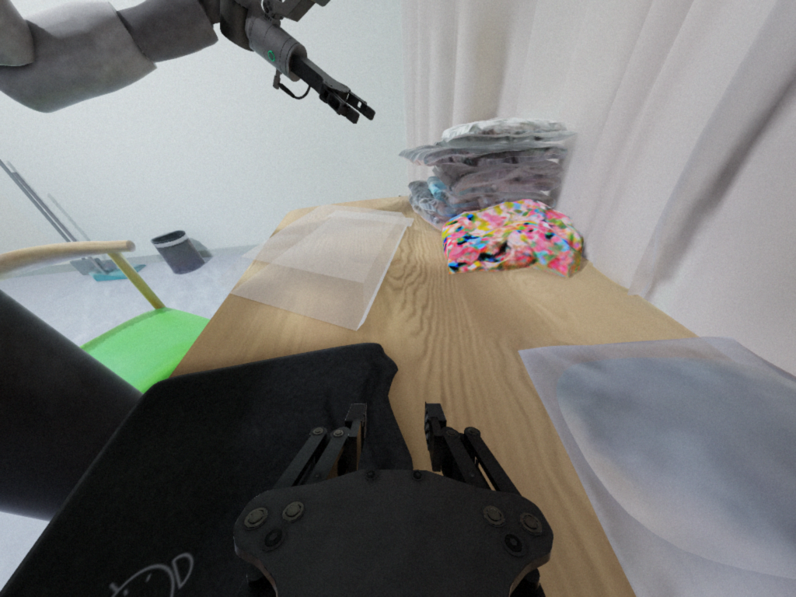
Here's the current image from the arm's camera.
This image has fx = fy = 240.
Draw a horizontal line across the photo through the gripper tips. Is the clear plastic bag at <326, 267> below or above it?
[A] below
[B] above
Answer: B
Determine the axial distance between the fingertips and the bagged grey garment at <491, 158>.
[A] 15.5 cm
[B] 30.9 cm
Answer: B
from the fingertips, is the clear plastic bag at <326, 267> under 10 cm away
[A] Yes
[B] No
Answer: B
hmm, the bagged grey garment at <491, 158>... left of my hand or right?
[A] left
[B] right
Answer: B
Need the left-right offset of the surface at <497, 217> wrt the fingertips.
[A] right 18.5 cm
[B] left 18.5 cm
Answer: A
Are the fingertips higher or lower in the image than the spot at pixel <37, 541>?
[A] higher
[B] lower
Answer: A
